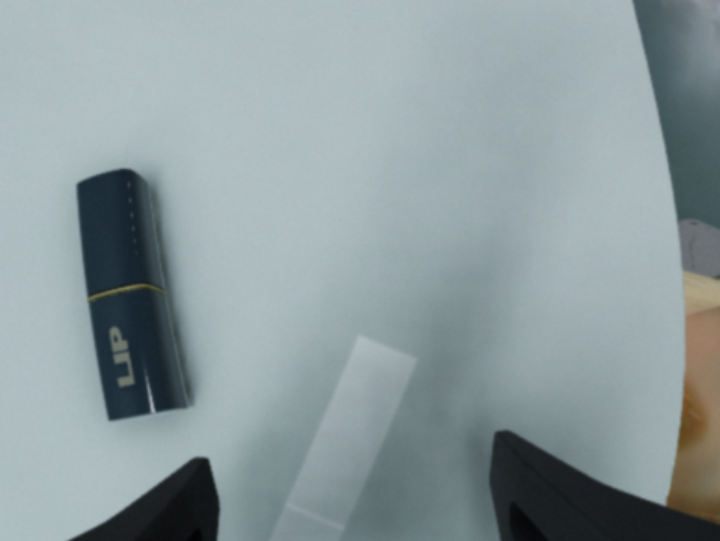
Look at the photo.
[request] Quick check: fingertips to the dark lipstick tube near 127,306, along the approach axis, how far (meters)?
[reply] 0.048
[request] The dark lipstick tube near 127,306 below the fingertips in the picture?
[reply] no
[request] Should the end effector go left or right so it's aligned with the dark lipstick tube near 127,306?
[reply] left
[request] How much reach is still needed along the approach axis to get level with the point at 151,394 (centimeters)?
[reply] 3.5
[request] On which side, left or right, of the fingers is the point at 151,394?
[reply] left
